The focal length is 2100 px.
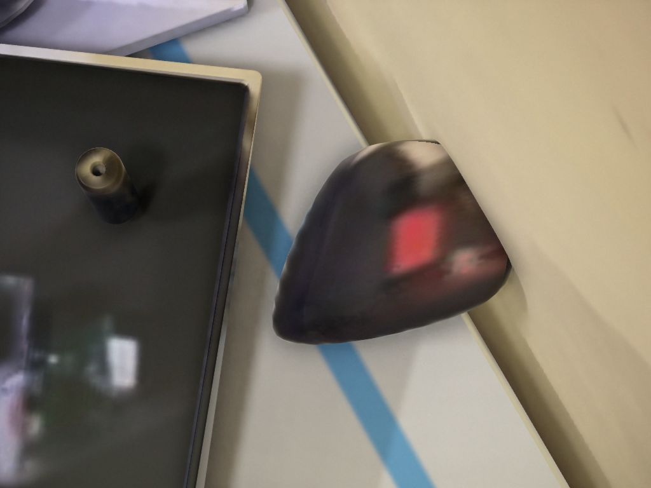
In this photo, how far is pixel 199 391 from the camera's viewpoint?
1.526 ft

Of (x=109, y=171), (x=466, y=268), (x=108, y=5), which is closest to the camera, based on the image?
(x=109, y=171)

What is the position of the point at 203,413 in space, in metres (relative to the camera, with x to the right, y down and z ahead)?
(-0.027, 0.037, 0.462)

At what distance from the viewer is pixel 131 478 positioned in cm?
47.2

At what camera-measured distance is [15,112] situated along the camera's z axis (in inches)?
19.01

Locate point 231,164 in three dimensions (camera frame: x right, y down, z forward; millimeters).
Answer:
(-21, -18, 478)

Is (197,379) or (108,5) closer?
(197,379)

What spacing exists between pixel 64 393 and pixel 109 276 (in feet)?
0.092

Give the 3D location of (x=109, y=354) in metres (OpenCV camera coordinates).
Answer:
(-0.049, 0.025, 0.476)

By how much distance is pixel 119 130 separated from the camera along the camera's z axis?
481 millimetres

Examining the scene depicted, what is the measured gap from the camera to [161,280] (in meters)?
0.477

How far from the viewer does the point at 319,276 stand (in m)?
0.480

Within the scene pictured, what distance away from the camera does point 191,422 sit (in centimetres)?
47.3

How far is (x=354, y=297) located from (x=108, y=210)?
6.0cm

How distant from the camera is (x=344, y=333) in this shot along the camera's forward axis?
18.82 inches

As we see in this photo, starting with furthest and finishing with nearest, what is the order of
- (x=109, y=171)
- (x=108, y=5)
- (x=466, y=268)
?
(x=108, y=5) > (x=466, y=268) > (x=109, y=171)

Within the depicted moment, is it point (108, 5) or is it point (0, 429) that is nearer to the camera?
point (0, 429)

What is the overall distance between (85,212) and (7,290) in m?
0.025

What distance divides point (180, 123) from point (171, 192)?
1.6 centimetres

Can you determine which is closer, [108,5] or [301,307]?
[301,307]

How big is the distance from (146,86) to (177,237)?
0.117 feet

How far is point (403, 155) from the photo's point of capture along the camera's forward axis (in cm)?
48.2
